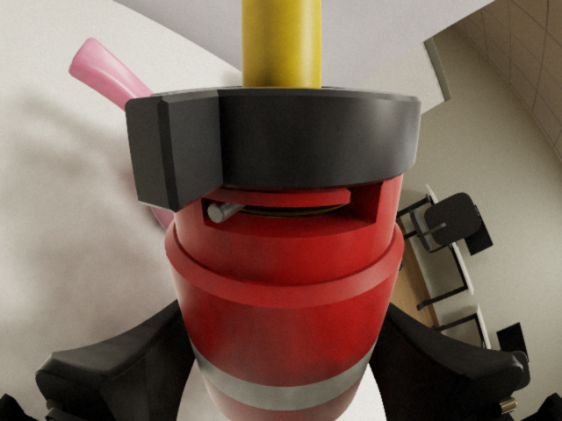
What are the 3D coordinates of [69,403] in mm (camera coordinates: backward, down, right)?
(-44, 45, -50)

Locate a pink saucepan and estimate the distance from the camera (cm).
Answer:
[102, 79], 10.2 cm

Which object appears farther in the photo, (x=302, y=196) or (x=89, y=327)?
(x=89, y=327)

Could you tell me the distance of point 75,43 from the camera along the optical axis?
0.16 metres

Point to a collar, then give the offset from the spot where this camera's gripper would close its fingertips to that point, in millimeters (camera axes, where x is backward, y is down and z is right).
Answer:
(270, 146), offset (75, -53, -2)

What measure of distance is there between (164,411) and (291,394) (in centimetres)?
4.1

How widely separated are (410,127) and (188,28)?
359 millimetres

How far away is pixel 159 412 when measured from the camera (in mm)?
66

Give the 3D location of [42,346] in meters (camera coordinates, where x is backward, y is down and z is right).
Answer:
(-0.086, 0.059, -0.105)

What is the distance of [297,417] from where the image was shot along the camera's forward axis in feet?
0.25

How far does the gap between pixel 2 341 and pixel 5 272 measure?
0.103ft

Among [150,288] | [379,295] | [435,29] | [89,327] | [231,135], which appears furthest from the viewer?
[435,29]

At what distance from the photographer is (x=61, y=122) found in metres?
0.14

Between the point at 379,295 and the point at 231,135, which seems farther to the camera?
the point at 379,295

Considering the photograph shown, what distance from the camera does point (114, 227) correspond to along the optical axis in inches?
5.67

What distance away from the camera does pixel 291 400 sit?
2.76 inches

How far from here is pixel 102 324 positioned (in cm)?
11.4

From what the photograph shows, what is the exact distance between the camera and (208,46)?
334 mm

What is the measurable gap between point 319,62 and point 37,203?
0.479 ft
